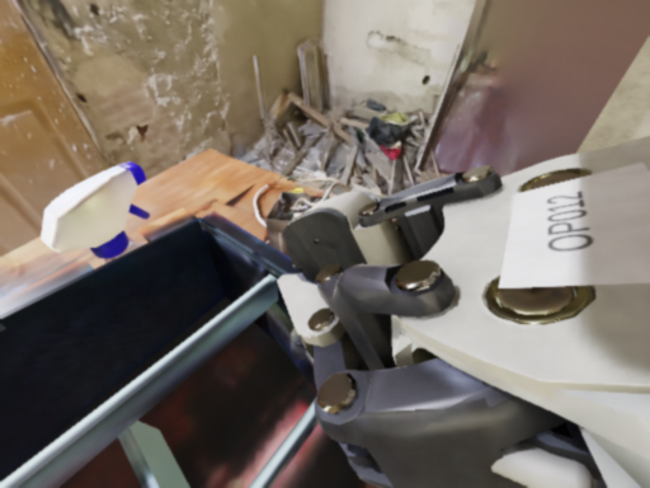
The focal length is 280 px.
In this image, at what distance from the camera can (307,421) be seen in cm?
9.0

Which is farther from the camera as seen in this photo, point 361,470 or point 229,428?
point 229,428

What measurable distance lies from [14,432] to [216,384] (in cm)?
7.9

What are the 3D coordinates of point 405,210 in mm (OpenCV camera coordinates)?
(25, -10, 87)

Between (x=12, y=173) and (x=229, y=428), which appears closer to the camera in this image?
(x=229, y=428)

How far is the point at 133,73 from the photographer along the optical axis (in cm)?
131.3

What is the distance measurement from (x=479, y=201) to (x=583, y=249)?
0.109 ft

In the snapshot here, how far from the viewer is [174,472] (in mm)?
106

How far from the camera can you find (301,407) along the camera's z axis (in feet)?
0.49

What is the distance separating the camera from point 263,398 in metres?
0.15

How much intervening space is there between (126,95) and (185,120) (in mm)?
346

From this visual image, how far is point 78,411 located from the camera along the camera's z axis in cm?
13.9

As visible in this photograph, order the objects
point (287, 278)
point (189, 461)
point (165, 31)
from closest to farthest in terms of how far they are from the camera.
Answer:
1. point (287, 278)
2. point (189, 461)
3. point (165, 31)

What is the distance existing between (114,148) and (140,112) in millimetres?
218

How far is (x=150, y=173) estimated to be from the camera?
62.16 inches

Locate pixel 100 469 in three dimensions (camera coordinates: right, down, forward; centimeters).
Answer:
(-10.1, 10.1, 12.7)

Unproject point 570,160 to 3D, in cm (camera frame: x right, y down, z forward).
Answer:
(6.0, -2.0, 6.9)

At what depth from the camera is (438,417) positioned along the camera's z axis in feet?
0.13

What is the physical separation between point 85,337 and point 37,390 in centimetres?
2.6

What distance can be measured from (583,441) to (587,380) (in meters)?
0.02

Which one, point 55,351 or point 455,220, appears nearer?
point 455,220

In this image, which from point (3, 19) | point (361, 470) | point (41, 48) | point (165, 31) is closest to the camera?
point (361, 470)

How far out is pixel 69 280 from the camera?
4.40 inches
